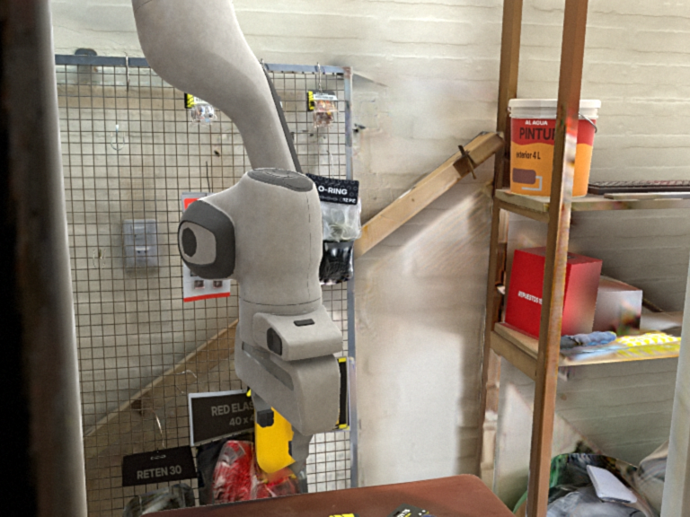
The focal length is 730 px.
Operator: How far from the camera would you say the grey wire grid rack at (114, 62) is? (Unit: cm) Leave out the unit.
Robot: 155.8
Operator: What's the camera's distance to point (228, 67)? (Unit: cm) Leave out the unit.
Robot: 80.5
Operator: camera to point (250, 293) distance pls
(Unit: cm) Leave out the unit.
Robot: 74.6
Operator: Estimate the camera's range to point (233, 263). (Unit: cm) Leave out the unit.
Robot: 75.8
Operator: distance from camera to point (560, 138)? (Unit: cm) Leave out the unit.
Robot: 153.2
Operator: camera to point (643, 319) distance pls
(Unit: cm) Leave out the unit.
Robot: 193.6
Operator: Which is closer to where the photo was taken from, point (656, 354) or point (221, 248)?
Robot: point (221, 248)
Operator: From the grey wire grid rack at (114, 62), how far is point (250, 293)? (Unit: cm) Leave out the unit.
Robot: 101.1
